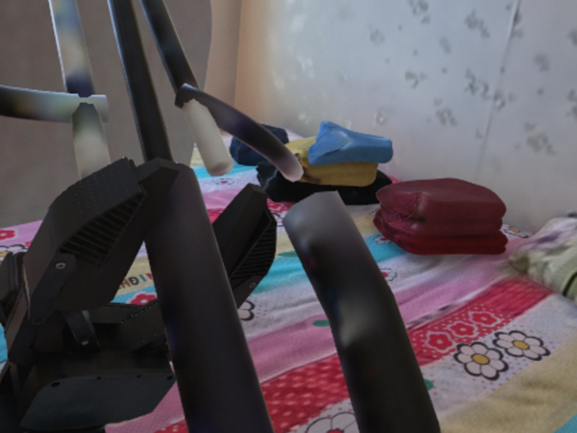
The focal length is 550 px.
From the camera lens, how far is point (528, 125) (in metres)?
1.34

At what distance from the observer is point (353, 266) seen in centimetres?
28.3

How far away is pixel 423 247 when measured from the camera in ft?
3.91

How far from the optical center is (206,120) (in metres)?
0.32

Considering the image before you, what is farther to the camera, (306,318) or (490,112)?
(490,112)

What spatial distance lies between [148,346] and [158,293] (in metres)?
0.08

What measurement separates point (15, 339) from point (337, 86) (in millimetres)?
1675

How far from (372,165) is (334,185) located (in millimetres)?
112

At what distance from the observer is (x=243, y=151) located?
5.520 feet

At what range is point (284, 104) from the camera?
2081 millimetres

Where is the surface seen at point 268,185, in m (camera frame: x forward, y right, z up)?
(1.429, -0.050, 0.081)

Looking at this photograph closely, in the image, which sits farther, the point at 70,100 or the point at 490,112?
the point at 490,112

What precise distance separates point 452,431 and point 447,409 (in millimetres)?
42

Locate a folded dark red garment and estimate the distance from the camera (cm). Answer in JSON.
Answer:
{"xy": [449, 217], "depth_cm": 118.3}

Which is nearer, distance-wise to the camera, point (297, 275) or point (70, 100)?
point (70, 100)

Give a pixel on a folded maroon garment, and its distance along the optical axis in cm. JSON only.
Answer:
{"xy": [434, 246], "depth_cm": 119.5}

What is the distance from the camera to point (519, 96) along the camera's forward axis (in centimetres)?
134.8

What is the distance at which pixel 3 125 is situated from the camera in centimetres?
75.9

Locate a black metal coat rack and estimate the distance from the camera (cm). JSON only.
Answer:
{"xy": [186, 261], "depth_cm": 25.1}

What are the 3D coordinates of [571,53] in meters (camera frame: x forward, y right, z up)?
(1.235, 0.657, 0.378)

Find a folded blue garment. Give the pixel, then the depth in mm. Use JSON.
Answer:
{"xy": [339, 148], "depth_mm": 1330}
